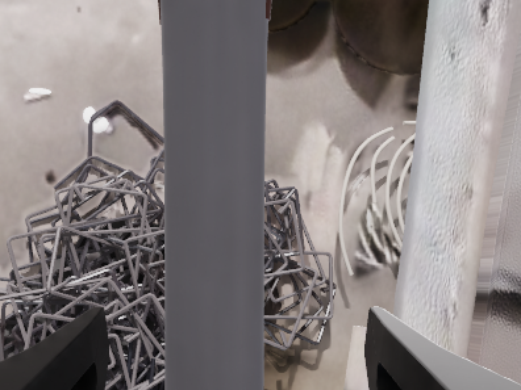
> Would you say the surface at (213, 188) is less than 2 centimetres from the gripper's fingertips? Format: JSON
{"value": false}
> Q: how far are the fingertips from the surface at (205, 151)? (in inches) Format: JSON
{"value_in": 1.7}
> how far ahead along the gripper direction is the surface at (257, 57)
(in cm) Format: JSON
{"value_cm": 2.2}
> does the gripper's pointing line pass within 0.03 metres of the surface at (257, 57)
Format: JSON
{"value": false}
